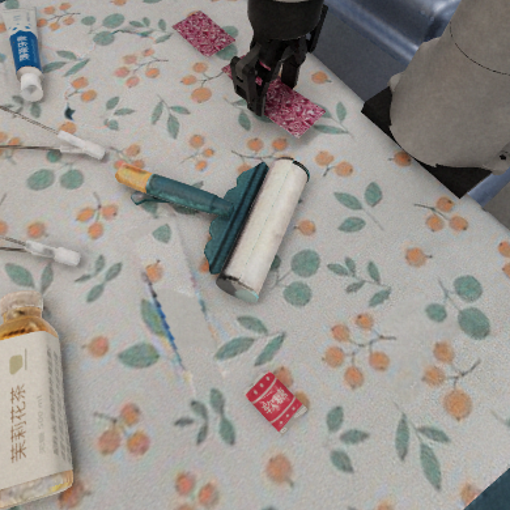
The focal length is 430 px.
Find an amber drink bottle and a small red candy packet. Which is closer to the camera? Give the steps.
Amber drink bottle: at (28, 428), depth ~ 37.8 cm
Small red candy packet: at (290, 408), depth ~ 42.4 cm
Depths: 37.8 < 42.4
Closer to the camera: amber drink bottle
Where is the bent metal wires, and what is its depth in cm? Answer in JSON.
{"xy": [75, 141], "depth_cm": 53.2}
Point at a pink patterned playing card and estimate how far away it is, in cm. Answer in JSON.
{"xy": [216, 37], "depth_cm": 64.9}
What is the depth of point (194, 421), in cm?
42.7
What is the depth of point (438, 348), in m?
0.453
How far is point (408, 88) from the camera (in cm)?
52.5
